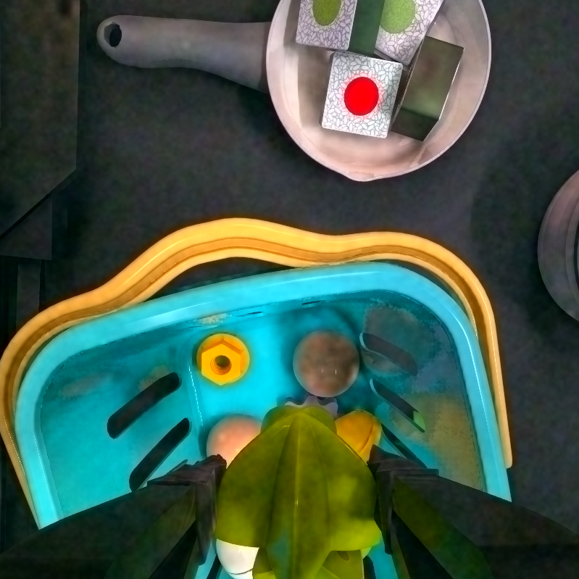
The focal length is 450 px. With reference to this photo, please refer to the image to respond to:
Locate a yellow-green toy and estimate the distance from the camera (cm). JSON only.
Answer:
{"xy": [289, 503], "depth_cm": 11.3}

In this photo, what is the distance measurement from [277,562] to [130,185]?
235 mm

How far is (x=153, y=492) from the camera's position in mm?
104

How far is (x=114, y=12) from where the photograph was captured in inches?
10.80

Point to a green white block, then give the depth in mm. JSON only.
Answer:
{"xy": [354, 21], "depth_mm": 222}

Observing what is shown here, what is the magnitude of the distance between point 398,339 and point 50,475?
0.159 metres

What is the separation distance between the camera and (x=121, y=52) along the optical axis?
251mm

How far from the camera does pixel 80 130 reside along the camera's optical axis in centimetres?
25.0

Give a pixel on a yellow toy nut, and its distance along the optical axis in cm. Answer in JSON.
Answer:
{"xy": [213, 374], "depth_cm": 28.1}

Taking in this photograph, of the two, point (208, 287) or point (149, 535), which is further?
point (208, 287)

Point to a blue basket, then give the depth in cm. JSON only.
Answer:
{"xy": [122, 322], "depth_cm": 16.1}

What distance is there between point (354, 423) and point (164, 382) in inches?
5.05

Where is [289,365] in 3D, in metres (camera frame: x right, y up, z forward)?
(0.000, -0.051, 0.295)

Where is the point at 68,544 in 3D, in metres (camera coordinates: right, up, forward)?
(-0.037, -0.043, 0.074)

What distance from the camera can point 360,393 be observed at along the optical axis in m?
0.296

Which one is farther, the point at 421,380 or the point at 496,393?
the point at 421,380

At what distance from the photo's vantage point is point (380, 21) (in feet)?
0.797

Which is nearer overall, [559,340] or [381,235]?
[381,235]

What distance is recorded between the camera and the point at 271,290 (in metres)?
0.159

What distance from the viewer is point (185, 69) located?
27.7 centimetres

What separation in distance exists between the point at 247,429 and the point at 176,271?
15.1 cm
